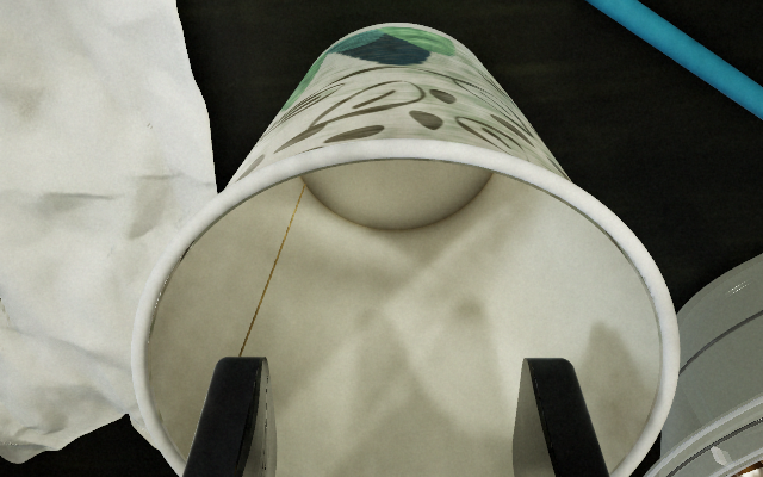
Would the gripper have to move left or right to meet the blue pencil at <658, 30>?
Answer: The answer is right.
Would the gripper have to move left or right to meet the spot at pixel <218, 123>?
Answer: The answer is left.
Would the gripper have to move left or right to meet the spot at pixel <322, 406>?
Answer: The answer is left.
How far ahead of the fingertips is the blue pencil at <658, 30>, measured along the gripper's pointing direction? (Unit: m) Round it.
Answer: Close to 0.11 meters.
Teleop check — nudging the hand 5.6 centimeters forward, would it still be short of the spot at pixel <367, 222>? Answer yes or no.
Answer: Yes
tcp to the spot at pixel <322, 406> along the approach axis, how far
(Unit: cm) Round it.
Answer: 4 centimeters more.
